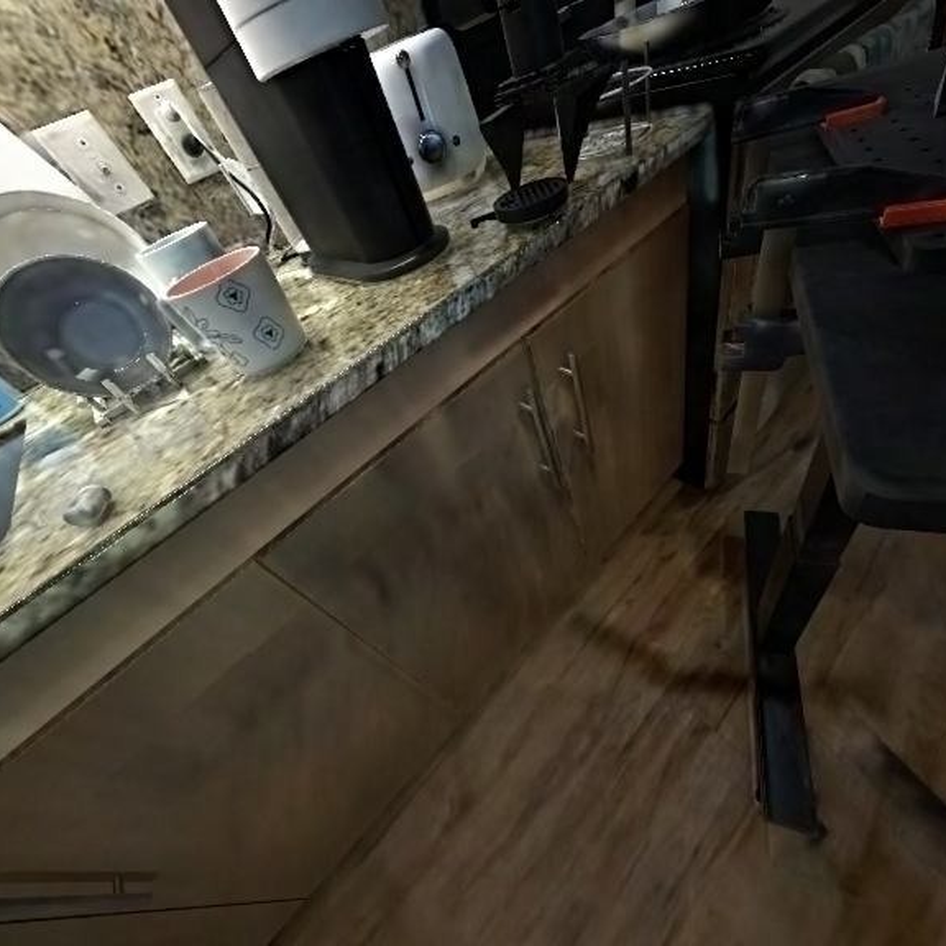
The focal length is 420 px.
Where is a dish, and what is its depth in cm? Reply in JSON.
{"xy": [53, 317], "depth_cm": 46.6}
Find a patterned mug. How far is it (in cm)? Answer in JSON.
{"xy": [234, 322], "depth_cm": 39.8}
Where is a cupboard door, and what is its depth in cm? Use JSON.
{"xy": [498, 516], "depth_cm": 68.7}
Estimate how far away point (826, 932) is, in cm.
63.9
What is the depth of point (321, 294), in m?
0.57
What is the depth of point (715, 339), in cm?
83.2
